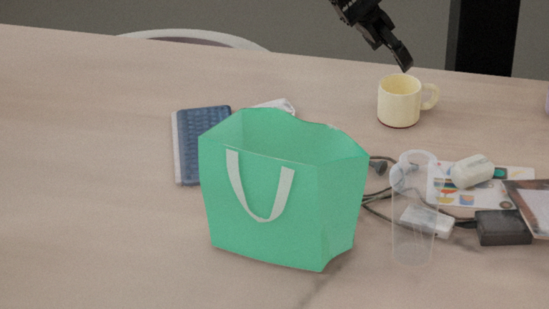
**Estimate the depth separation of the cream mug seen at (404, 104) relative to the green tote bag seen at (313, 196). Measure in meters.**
~0.47 meters

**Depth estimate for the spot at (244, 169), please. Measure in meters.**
~1.90 meters

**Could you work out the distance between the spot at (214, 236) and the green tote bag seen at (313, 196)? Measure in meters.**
~0.26 meters

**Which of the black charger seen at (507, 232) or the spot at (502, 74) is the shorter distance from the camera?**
the black charger seen at (507, 232)

